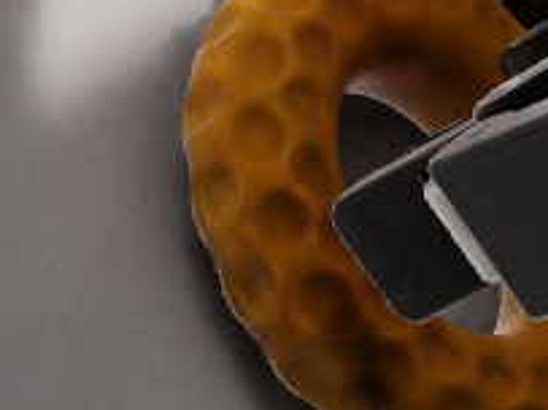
Prompt: Compute the depth of the point at (516,265) in camera coordinates.
a. 47 cm
b. 95 cm
Response: b

Prompt: what depth is the point at (387,306) at
a. 71 cm
b. 103 cm
Response: b

Prompt: What depth does the camera see the point at (120,12) at?
a. 105 cm
b. 254 cm
c. 395 cm
d. 163 cm
Response: a

